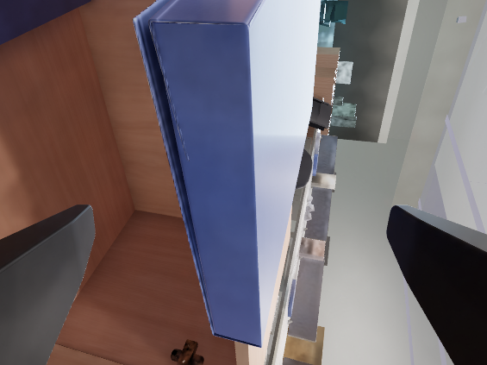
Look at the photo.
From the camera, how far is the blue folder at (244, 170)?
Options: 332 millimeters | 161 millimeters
161 millimeters
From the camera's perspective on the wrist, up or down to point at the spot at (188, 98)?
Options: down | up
up
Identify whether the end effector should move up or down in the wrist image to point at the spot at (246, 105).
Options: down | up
up
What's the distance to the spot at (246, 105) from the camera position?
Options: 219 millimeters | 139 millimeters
139 millimeters
